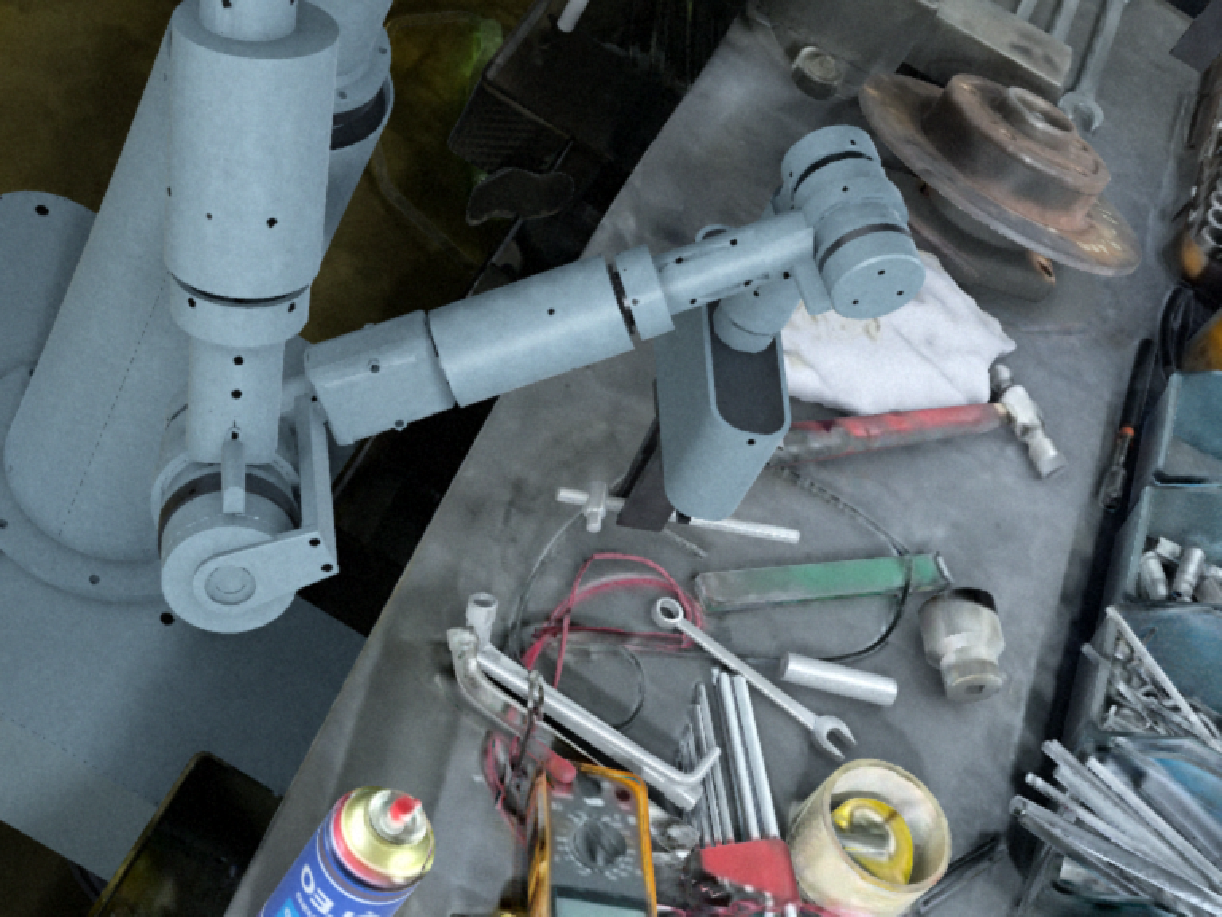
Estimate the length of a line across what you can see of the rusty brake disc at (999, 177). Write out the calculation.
True span ≈ 18.9 cm
Edges: (957, 75), (1048, 295)
Span in pixels = √((1048 - 957)² + (295 - 75)²) = 238 px
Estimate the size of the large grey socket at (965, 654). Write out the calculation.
True span ≈ 7.7 cm
Edges: (952, 589), (976, 702)
Span in pixels = √((976 - 952)² + (702 - 589)²) = 116 px
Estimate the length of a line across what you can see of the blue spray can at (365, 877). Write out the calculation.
True span ≈ 5.6 cm
Edges: (310, 838), (402, 903)
Span in pixels = √((402 - 310)² + (903 - 838)²) = 113 px
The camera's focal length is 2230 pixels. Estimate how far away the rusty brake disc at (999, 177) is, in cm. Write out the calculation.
Distance = focal length · true span / span in pixels = 2230 · 18.9 / 238 = 177.1 cm
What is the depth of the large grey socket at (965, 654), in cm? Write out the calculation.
Distance = focal length · true span / span in pixels = 2230 · 7.7 / 116 = 148.0 cm
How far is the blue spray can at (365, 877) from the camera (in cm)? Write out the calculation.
Distance = focal length · true span / span in pixels = 2230 · 5.6 / 113 = 110.5 cm
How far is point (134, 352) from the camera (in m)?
1.658
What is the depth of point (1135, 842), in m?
1.420
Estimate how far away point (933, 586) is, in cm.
155.7
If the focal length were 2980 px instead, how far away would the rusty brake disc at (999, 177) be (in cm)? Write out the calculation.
Distance = focal length · true span / span in pixels = 2980 · 18.9 / 238 = 236.6 cm
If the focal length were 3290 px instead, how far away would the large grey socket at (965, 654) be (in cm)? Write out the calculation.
Distance = focal length · true span / span in pixels = 3290 · 7.7 / 116 = 218.4 cm
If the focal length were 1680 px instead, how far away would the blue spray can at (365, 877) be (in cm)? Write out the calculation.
Distance = focal length · true span / span in pixels = 1680 · 5.6 / 113 = 83.3 cm
